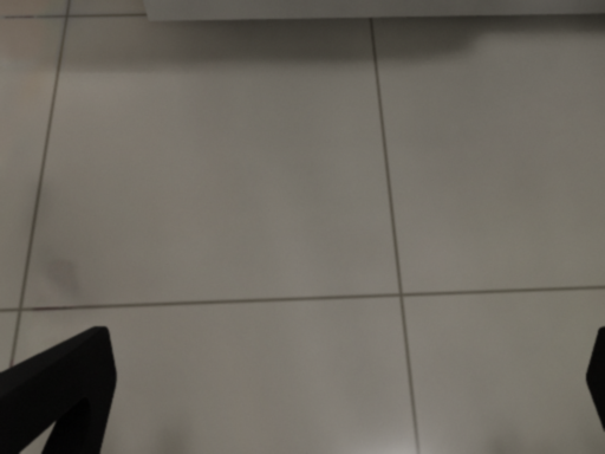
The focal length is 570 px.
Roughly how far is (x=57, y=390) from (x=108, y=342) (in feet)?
0.08

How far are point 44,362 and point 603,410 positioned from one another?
10.5 centimetres

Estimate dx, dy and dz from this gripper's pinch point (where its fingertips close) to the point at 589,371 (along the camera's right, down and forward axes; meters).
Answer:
(0.050, 0.004, 0.001)

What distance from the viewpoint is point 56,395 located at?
0.09 meters

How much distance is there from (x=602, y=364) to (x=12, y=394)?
106mm

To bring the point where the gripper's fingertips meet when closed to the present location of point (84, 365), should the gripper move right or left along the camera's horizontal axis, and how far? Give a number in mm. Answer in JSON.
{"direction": "left", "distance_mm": 50}

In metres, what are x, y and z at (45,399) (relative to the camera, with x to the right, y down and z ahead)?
(-0.040, 0.027, 0.089)

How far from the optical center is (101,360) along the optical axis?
0.11 metres

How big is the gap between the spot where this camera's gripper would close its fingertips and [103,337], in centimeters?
5.0

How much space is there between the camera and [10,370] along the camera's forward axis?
8.8 cm

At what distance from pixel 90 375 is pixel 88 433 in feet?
0.03

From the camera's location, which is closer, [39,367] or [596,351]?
[39,367]

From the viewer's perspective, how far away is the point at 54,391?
0.09 meters

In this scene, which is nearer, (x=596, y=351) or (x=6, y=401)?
(x=6, y=401)

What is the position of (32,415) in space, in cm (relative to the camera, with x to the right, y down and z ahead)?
(-4.0, 2.8, 8.5)

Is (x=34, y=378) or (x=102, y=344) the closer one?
(x=34, y=378)

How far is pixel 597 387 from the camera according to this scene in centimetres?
11.7

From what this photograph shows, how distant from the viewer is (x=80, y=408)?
10.6cm

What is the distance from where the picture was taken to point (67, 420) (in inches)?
4.15

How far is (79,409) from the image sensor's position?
0.348 ft

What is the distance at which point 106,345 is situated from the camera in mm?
115

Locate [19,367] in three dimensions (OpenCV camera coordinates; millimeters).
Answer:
(-44, 22, 90)

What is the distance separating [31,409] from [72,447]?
0.02 meters
